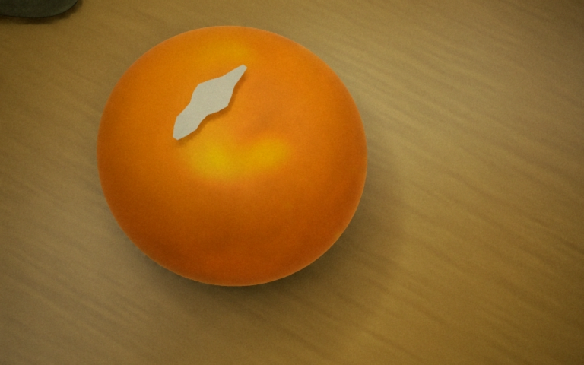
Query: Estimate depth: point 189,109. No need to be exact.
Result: 0.27 m.
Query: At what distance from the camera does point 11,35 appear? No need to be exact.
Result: Its depth is about 0.36 m.
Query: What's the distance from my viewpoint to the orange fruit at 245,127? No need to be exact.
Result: That's 0.27 m.
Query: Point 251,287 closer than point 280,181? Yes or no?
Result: No
